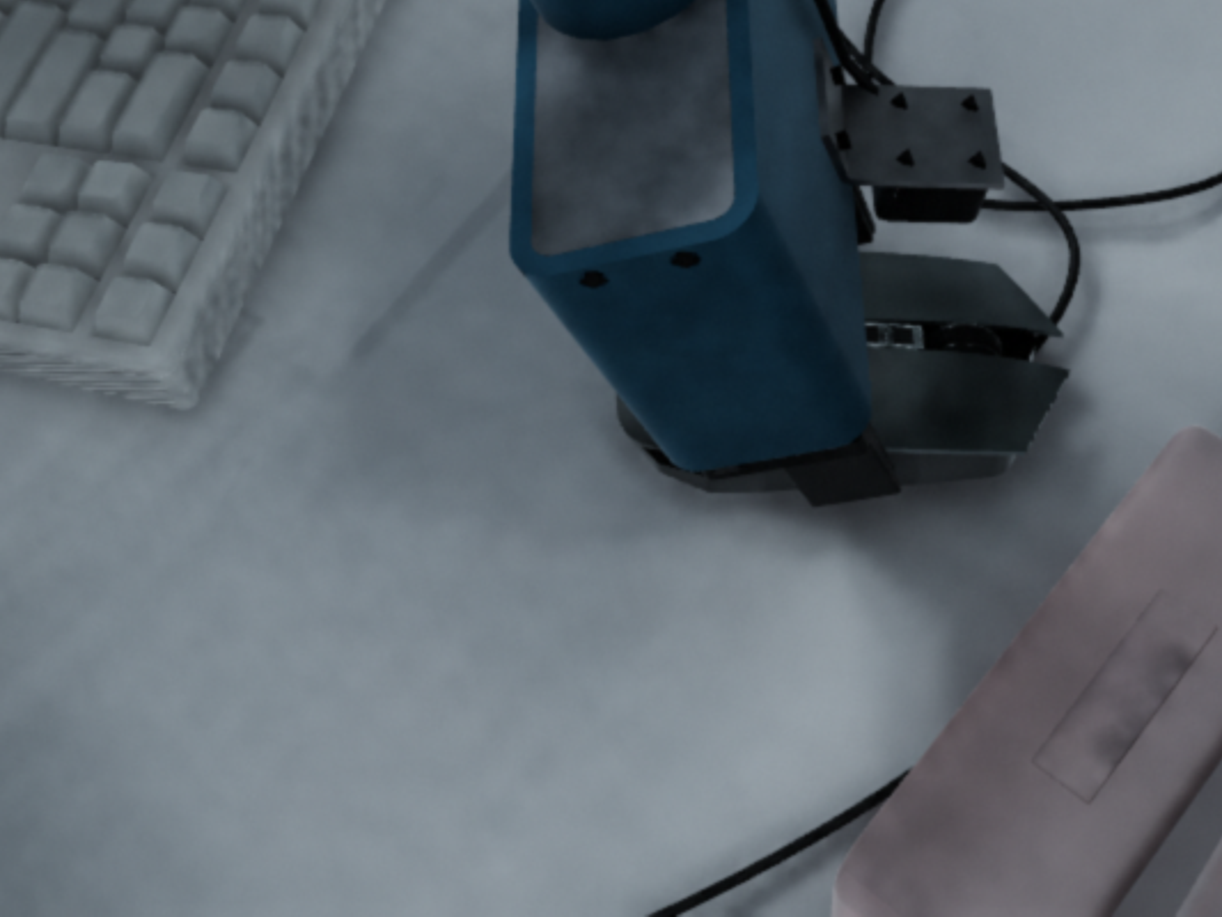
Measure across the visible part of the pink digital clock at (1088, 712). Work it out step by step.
True span ~ 4.6 cm
Opposite edges: (1006, 649), (1196, 796)
Span in the image = sqrt((1196 - 1006)**2 + (796 - 649)**2) = 240 px
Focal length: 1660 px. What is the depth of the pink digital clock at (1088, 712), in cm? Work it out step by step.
Depth = focal length * true span / span in the image = 1660 * 4.6 / 240 = 31.8 cm
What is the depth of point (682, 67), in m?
0.304
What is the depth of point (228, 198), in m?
0.492
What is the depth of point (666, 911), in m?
0.391
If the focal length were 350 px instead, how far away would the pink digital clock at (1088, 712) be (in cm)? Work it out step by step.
Depth = focal length * true span / span in the image = 350 * 4.6 / 240 = 6.7 cm
